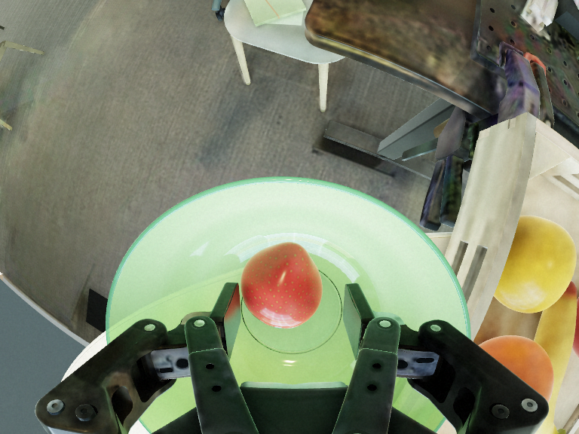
Taking depth into account, what's the distance between the spot at pixel (436, 62) and the red strawberry at pixel (280, 288) (inches)? -> Roughly 8.5 in
Taking depth into account, what's the distance between the spot at pixel (233, 297) and the white chair at pixel (286, 39) (inches)? -> Roughly 34.3 in
Taking depth into account, what's the distance between the spot at pixel (264, 312) and the spot at pixel (366, 55) (inches)? -> Roughly 8.0 in
Taking depth into account, what's the distance between the spot at pixel (564, 114) and the spot at pixel (572, 337) (inches)? -> Roughly 8.0 in
Could you check if the red strawberry at pixel (280, 288) is closer to the camera than 10 in? Answer yes or no. -> Yes
Which is nearest the camera out of the white chair at pixel (286, 39) and the spot at pixel (436, 62)? -> The spot at pixel (436, 62)
